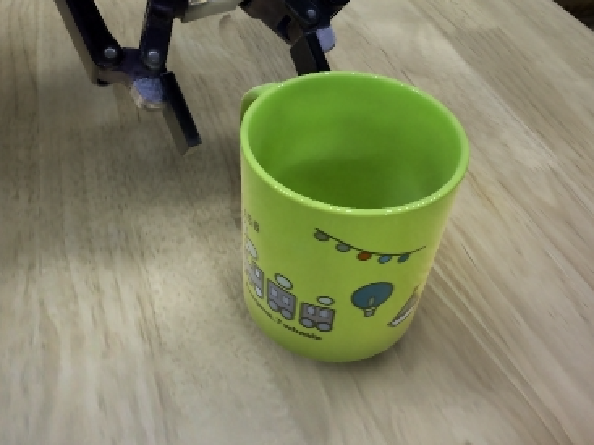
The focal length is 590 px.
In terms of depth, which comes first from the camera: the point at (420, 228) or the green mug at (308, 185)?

the point at (420, 228)

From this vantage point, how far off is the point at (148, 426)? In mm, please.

237mm

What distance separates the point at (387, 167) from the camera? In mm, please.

275mm

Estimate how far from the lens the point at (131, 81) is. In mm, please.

264mm

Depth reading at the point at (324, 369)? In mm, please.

260mm

